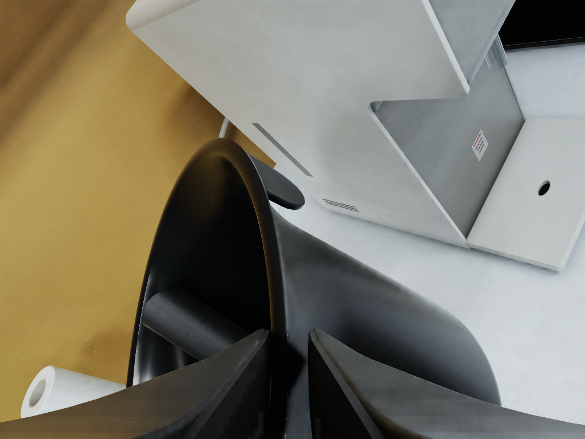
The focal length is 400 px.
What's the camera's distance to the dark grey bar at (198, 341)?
8.2 inches.
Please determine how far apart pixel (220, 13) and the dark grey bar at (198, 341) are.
9.2 inches.
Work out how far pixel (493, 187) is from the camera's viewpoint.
18.3 inches.
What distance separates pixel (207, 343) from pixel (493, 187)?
15.3 inches.
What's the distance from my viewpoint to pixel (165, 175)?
23.7 inches.
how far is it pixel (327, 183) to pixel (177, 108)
9.9 inches.
